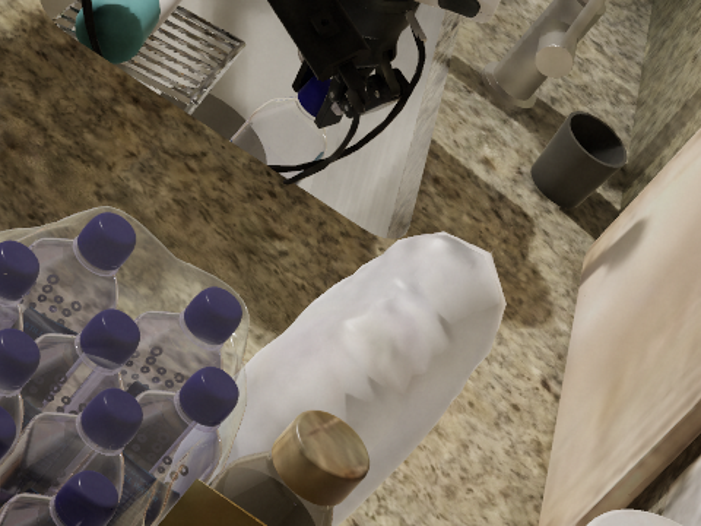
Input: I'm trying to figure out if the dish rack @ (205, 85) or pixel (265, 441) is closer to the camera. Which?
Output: pixel (265, 441)
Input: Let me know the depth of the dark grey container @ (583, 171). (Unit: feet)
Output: 8.5 ft
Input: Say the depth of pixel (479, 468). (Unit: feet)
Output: 7.6 ft
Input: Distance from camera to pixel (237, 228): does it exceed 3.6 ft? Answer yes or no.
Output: yes
